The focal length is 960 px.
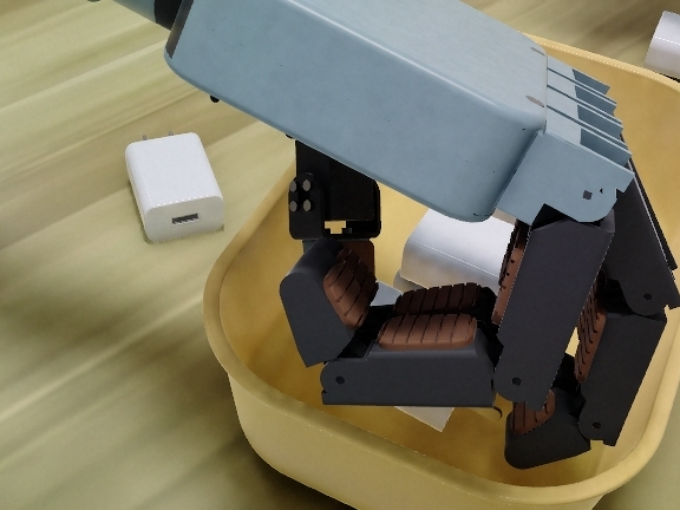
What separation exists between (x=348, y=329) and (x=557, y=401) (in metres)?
0.095

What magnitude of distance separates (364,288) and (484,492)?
7.2 centimetres

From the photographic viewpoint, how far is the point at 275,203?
0.367 metres

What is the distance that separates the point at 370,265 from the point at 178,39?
143mm

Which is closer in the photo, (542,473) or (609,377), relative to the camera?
(609,377)

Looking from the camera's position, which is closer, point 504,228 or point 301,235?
point 301,235

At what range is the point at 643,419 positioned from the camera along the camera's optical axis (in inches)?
12.40

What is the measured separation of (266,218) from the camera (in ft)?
1.190

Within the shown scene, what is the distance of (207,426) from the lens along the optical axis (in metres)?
0.373

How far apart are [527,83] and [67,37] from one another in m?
0.373

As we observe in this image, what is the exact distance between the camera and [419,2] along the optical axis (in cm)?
27.4

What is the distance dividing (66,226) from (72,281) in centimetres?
3.5

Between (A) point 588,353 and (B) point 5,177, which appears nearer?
(A) point 588,353

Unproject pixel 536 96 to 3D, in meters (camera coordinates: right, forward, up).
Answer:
(0.048, 0.236, 0.039)

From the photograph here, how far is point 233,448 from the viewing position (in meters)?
0.367

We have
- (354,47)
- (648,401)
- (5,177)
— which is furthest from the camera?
(5,177)

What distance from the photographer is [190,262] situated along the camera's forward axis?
432 millimetres

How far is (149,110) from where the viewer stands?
505 mm

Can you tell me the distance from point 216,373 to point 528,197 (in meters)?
0.200

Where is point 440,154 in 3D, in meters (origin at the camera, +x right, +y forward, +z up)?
(0.023, 0.219, 0.023)

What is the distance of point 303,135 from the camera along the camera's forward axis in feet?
0.733

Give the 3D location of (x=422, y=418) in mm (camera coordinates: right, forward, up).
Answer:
(28, 330, -56)

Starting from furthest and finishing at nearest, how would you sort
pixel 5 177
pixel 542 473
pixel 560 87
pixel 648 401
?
pixel 5 177
pixel 542 473
pixel 648 401
pixel 560 87
